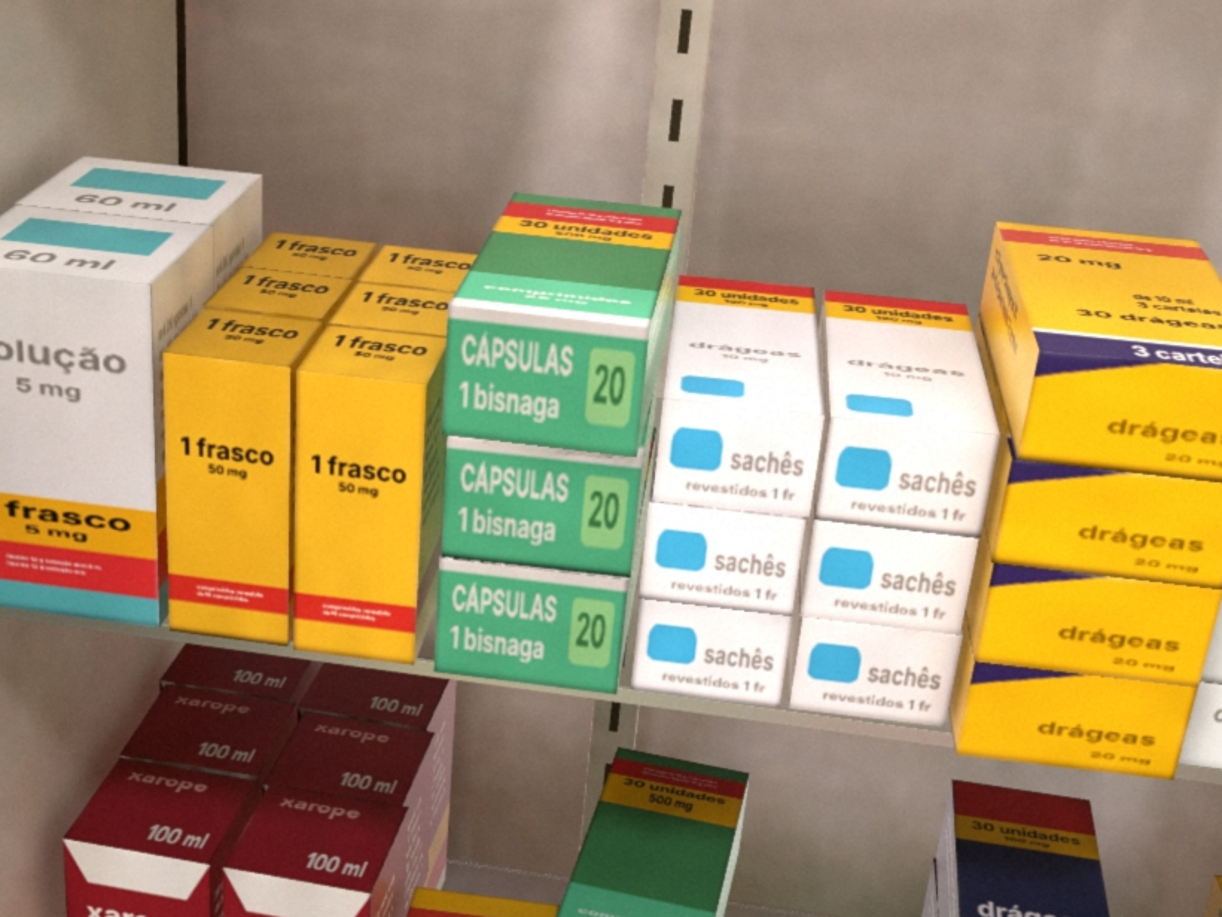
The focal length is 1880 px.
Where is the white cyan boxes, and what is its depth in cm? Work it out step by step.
Position in the image: (725, 643)
Edge pixels: (652, 479), (811, 500)
Size in pixels = sqrt((811 - 652)^2 + (500 - 479)^2) = 160 px
Real size: about 4.3 cm
Depth = focal length * real size / size in pixels = 1880 * 4.3 / 160 = 50.5 cm
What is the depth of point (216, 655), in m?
0.80
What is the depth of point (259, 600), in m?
0.54
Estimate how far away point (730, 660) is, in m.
0.53
